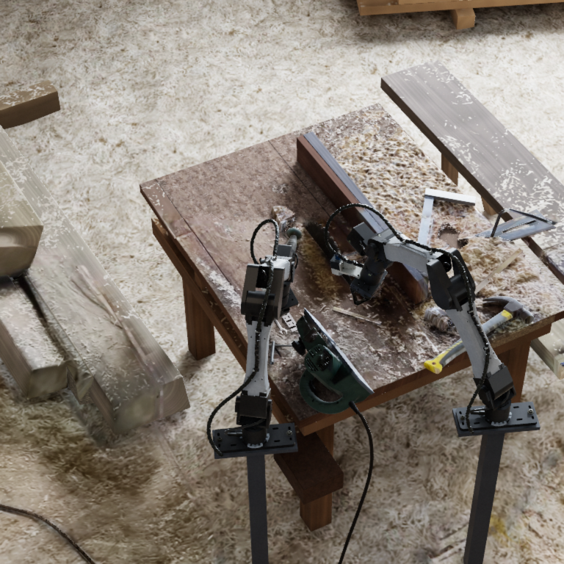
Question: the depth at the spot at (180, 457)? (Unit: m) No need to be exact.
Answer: Around 4.3 m.

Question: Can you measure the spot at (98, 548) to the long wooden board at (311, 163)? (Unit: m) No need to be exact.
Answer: I get 1.3 m.

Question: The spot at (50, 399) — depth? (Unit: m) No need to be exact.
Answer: That's 4.5 m.

